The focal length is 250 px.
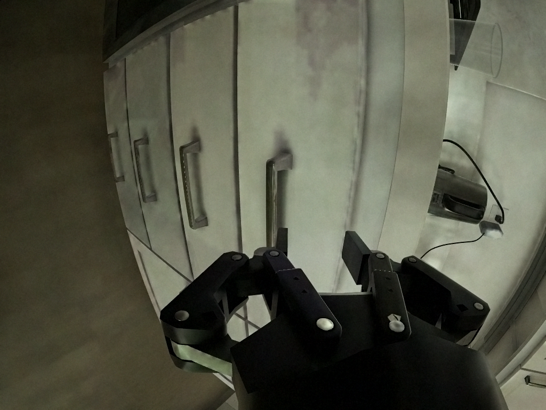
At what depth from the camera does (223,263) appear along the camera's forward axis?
11.2 cm

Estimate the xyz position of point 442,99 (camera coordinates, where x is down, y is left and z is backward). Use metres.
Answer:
(-0.081, -0.130, -0.146)

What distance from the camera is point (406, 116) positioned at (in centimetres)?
16.9

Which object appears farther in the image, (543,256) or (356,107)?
(543,256)

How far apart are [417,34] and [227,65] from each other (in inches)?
8.97

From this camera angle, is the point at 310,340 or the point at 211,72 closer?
the point at 310,340

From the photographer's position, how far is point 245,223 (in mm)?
357

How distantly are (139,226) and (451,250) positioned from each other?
3.458ft

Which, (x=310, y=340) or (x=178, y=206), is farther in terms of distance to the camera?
(x=178, y=206)

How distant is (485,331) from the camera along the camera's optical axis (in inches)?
26.52

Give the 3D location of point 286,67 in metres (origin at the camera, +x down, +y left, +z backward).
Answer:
(-0.146, -0.014, -0.235)

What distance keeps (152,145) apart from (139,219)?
0.911 ft

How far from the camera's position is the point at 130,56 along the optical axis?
16.64 inches

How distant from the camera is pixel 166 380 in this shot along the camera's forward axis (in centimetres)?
123.0

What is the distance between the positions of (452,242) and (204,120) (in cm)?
84.6

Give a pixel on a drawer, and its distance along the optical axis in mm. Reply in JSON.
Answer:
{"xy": [121, 169], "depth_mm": 623}

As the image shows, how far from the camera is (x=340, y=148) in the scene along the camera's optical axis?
0.762 ft

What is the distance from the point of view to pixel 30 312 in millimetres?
547

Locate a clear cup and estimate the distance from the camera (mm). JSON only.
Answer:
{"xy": [483, 44], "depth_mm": 149}
